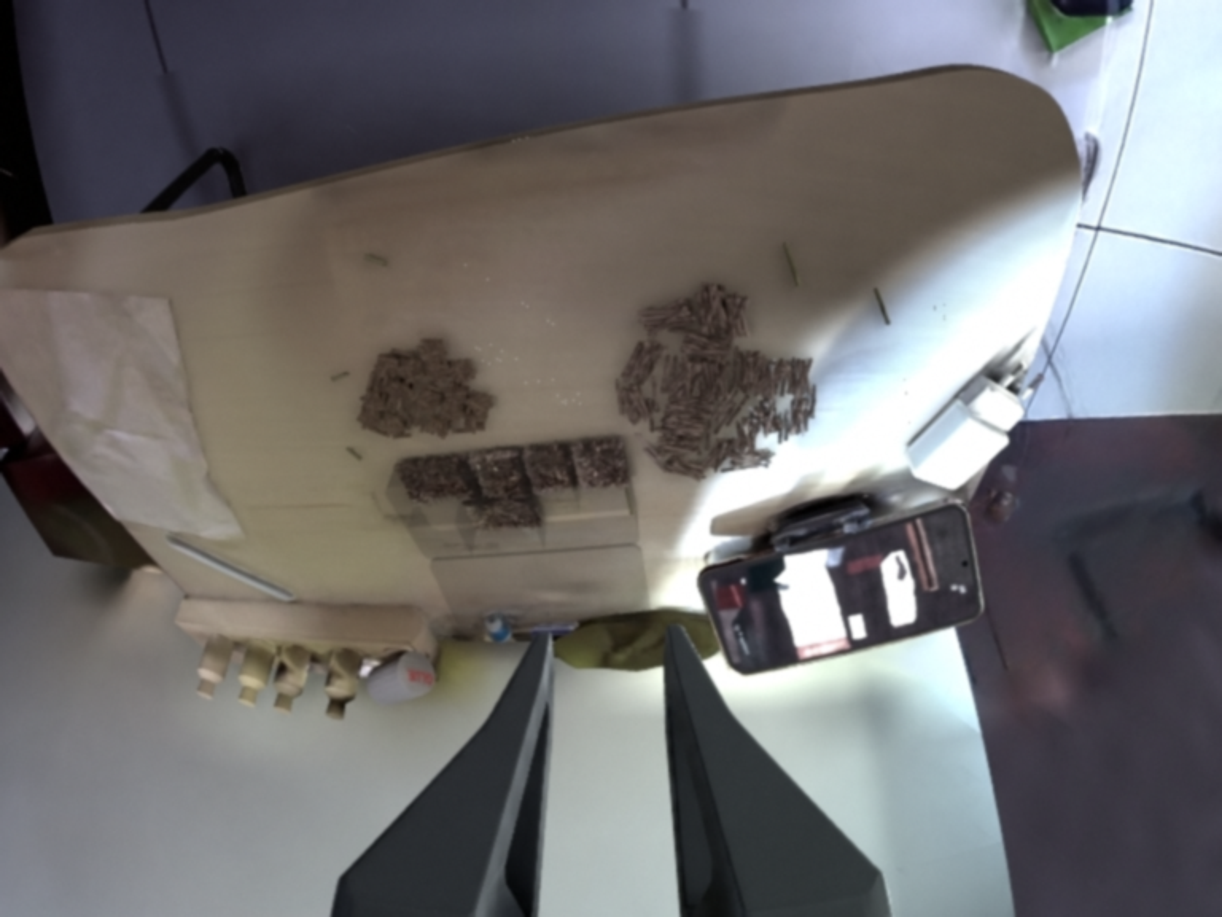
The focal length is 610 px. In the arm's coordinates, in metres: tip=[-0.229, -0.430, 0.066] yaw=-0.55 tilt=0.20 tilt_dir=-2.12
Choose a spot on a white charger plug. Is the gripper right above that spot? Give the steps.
White charger plug: at (966, 422)
Spot straight below the gripper: (608, 300)
Gap right in the picture: about 0.170 m
Gap up in the picture: about -0.047 m
Picture right, in the arm's axes = (cos(yaw), sin(yaw)) = (cos(-0.55), sin(-0.55)) = (0.853, -0.523)
Picture up, in the arm's axes = (-sin(yaw), cos(yaw)) = (0.523, 0.853)
Move = gap right * picture right + gap up * picture up = 0.170 * (0.853, -0.523) + (-0.047) * (0.523, 0.853) = (0.120, -0.129) m
New position = tip + move = (-0.229, -0.430) + (0.120, -0.129) = (-0.109, -0.559) m
Distance to move = sqrt(0.120^2 + (-0.129)^2) = 0.176 m
Lined up (within 0.02 m)? 0.176 >= 0.02, so no
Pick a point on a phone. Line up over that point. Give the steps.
Phone: at (891, 596)
Spot straight below the gripper: (608, 300)
Gap right in the picture: about 0.156 m
Gap up in the picture: about -0.149 m
Picture right, in the arm's axes = (cos(yaw), sin(yaw)) = (cos(-0.55), sin(-0.55)) = (0.853, -0.523)
Picture up, in the arm's axes = (-sin(yaw), cos(yaw)) = (0.523, 0.853)
Move = gap right * picture right + gap up * picture up = 0.156 * (0.853, -0.523) + (-0.149) * (0.523, 0.853) = (0.055, -0.209) m
New position = tip + move = (-0.229, -0.430) + (0.055, -0.209) = (-0.174, -0.639) m
Distance to move = sqrt(0.055^2 + (-0.209)^2) = 0.216 m
Lined up already (within 0.02 m)? 0.216 >= 0.02, so no
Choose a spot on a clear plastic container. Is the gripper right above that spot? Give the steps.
Clear plastic container: at (548, 577)
Spot straight below the gripper: (608, 300)
Gap right in the picture: about -0.035 m
Gap up in the picture: about -0.161 m
Picture right, in the arm's axes = (cos(yaw), sin(yaw)) = (cos(-0.55), sin(-0.55)) = (0.853, -0.523)
Picture up, in the arm's axes = (-sin(yaw), cos(yaw)) = (0.523, 0.853)
Move = gap right * picture right + gap up * picture up = -0.035 * (0.853, -0.523) + (-0.161) * (0.523, 0.853) = (-0.114, -0.119) m
New position = tip + move = (-0.229, -0.430) + (-0.114, -0.119) = (-0.343, -0.549) m
Distance to move = sqrt((-0.114)^2 + (-0.119)^2) = 0.165 m
Lined up (within 0.02 m)? 0.165 >= 0.02, so no
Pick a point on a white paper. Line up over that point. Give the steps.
White paper: at (86, 343)
Spot straight below the gripper: (608, 300)
Gap right in the picture: about -0.276 m
Gap up in the picture: about 0.001 m
Picture right, in the arm's axes = (cos(yaw), sin(yaw)) = (cos(-0.55), sin(-0.55)) = (0.853, -0.523)
Picture up, in the arm's axes = (-sin(yaw), cos(yaw)) = (0.523, 0.853)
Move = gap right * picture right + gap up * picture up = -0.276 * (0.853, -0.523) + 0.001 * (0.523, 0.853) = (-0.235, 0.145) m
New position = tip + move = (-0.229, -0.430) + (-0.235, 0.145) = (-0.464, -0.285) m
Distance to move = sqrt((-0.235)^2 + 0.145^2) = 0.276 m
Lined up already (within 0.02 m)? 0.276 >= 0.02, so no
